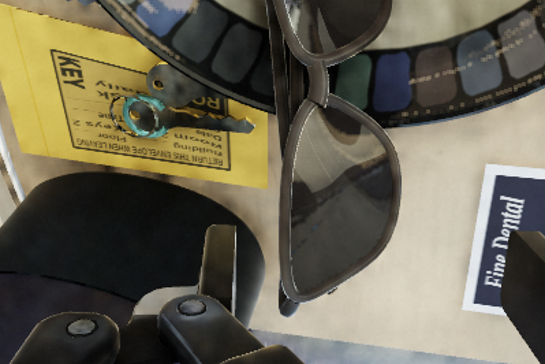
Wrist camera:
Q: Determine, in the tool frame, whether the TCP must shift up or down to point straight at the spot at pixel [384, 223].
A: down
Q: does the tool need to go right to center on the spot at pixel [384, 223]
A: Yes.
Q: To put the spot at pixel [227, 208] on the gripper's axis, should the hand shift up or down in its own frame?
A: down
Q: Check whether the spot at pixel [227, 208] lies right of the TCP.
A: No.
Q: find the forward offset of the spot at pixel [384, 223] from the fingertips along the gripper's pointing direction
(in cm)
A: 4.4
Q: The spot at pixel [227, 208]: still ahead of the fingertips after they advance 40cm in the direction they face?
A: No.
